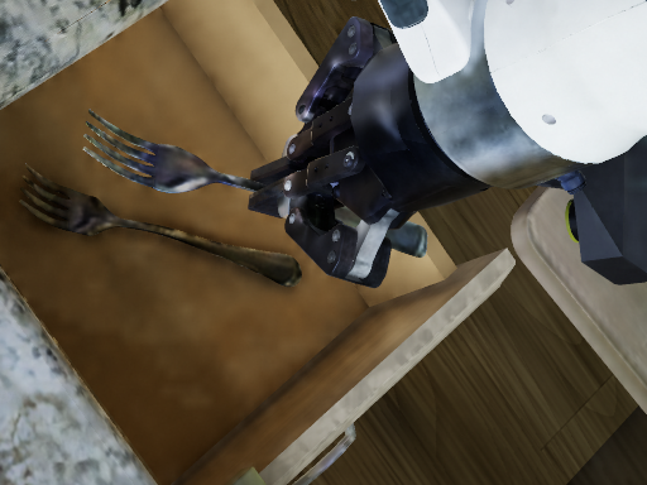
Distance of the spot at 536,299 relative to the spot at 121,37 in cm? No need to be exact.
Best guess: 118cm.
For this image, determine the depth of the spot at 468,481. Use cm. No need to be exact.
Looks like 207cm.
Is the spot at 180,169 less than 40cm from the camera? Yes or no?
No.
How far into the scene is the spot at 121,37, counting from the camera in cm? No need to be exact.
The camera is 109cm from the spot at 121,37.
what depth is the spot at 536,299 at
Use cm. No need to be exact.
Around 219cm.
